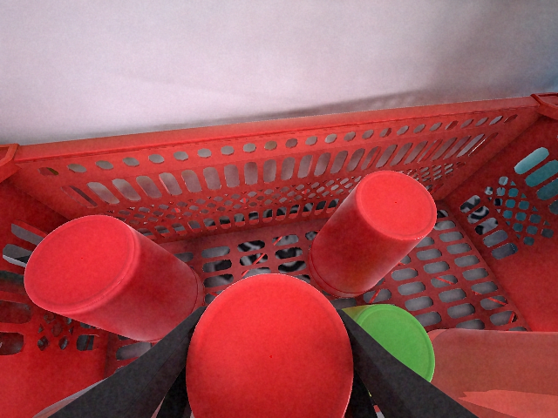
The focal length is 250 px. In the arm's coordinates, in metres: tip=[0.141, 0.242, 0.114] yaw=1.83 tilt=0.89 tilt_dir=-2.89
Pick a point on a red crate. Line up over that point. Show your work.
Red crate: pixel (29, 206)
Spot straight below the gripper: (269, 323)
Offset right in the picture ~ -0.162 m
Offset up in the picture ~ 0.070 m
Picture right, in the arm's axes = (cos(yaw), sin(yaw)) = (cos(1.83), sin(1.83)) = (-0.256, 0.967)
Picture up, in the arm's axes = (-sin(yaw), cos(yaw)) = (-0.967, -0.256)
Move = offset right * picture right + offset up * picture up = -0.162 * (-0.256, 0.967) + 0.070 * (-0.967, -0.256) = (-0.026, -0.175) m
Goal = tip + move = (0.141, 0.242) + (-0.026, -0.175) = (0.115, 0.067) m
Length of the move = sqrt((-0.026)**2 + (-0.175)**2) = 0.177 m
Lined up before the move (within 0.02 m)? 0.177 >= 0.02, so no
